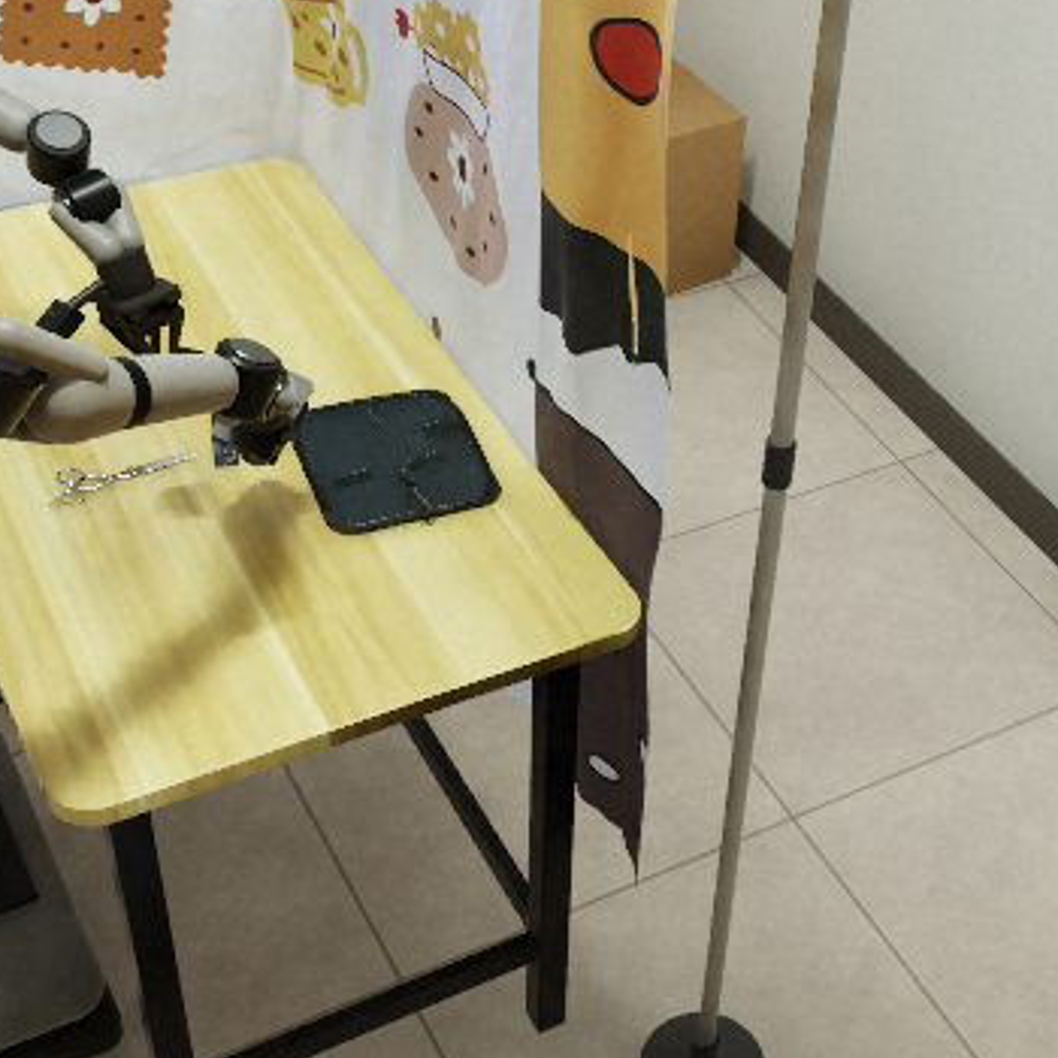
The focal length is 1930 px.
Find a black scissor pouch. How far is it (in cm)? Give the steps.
Location: (346, 470)
Opposite edges: (305, 476), (480, 447)
Apparent size = √((480 - 305)² + (476 - 447)²) = 177 px
Real size ≈ 19.1 cm
Depth = focal length · real size / apparent size = 1930 · 19.1 / 177 = 208.3 cm
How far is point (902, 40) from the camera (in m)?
3.194
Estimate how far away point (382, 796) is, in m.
2.722
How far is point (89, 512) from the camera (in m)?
2.020
